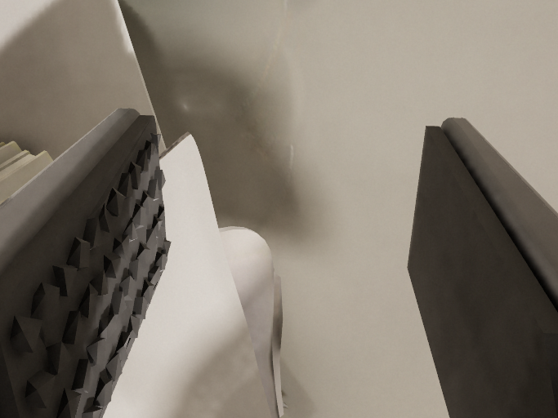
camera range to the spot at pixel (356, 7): 0.210 metres
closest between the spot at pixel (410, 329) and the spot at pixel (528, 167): The spot at pixel (528, 167)
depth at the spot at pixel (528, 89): 0.192 metres
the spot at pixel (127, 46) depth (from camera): 0.227 metres
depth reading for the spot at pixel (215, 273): 0.156 metres
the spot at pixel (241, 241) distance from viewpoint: 0.169 metres
